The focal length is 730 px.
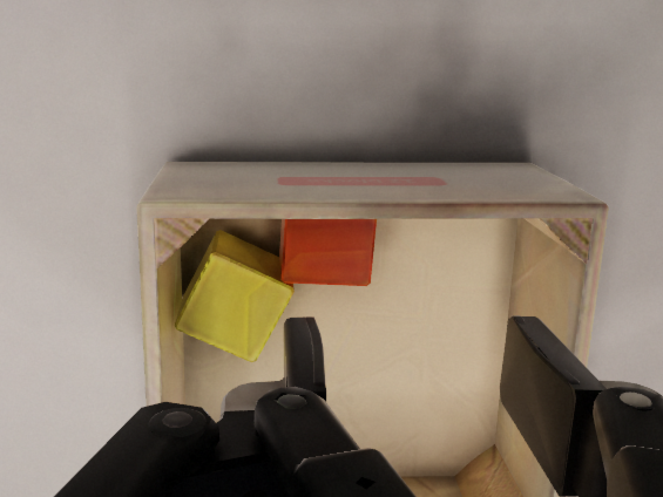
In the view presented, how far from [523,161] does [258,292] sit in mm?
107

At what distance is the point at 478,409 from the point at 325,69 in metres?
0.143

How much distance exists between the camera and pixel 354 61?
25.0cm

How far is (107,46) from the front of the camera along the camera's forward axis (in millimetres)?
241

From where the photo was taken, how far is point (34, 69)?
241 millimetres

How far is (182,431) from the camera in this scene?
108mm

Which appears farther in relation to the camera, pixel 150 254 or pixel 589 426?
pixel 150 254

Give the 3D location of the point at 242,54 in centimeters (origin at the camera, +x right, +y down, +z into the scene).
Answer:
(-3.1, -6.6, 24.6)

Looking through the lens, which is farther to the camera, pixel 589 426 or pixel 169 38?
pixel 169 38

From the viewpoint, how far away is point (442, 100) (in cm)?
25.7

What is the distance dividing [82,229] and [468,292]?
14.3 cm

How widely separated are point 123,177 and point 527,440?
165mm

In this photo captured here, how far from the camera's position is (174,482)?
10.2cm

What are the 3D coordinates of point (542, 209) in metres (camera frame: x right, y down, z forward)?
(0.058, -0.011, 0.207)

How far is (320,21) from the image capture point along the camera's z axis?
0.805 ft

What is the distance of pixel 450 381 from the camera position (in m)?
0.286
